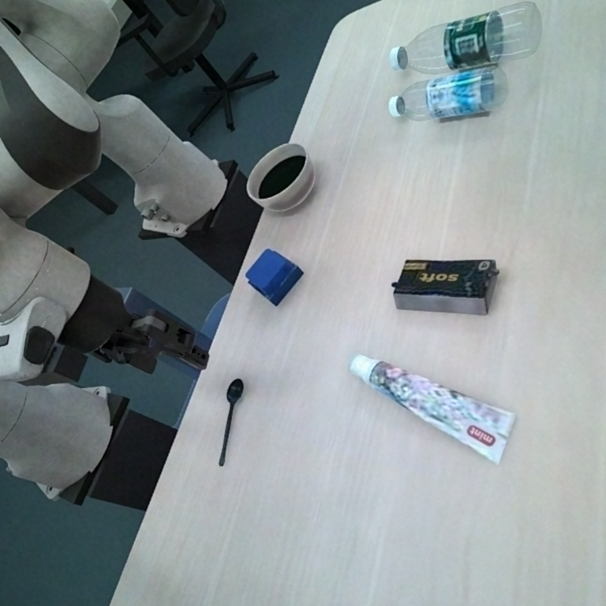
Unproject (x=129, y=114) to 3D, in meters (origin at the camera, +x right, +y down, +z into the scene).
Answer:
(-0.284, -0.309, 0.812)

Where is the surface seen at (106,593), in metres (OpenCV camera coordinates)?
(-0.611, 0.906, 1.546)

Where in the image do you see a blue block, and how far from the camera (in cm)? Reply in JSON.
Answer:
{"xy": [280, 276], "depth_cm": 71.3}

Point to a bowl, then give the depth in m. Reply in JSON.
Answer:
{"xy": [280, 171], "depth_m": 0.836}

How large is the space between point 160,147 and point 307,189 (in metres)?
0.280

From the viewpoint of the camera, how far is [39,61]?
0.444m

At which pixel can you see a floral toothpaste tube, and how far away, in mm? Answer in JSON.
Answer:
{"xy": [465, 411], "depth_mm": 493}

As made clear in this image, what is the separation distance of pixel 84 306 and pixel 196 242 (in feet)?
1.881

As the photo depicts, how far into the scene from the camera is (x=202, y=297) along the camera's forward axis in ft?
6.684

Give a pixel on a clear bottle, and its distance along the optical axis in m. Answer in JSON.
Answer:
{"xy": [506, 44], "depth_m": 0.678}

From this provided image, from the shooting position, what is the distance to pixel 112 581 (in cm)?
155.9

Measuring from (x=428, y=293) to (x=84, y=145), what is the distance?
0.383 metres

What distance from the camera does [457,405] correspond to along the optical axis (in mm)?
498

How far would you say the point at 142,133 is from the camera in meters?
0.834

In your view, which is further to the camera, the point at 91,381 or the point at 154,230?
the point at 91,381

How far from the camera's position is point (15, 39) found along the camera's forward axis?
0.435m

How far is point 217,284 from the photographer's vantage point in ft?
6.642

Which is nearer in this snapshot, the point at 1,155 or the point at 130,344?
the point at 1,155

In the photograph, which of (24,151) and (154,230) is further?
(154,230)

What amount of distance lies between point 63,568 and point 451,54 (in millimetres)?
1911

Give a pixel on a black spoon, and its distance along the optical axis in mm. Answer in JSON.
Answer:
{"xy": [238, 384], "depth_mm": 692}

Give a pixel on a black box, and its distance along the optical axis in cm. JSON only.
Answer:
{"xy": [443, 294], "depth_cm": 55.8}

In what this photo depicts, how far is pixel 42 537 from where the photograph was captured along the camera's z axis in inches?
72.42
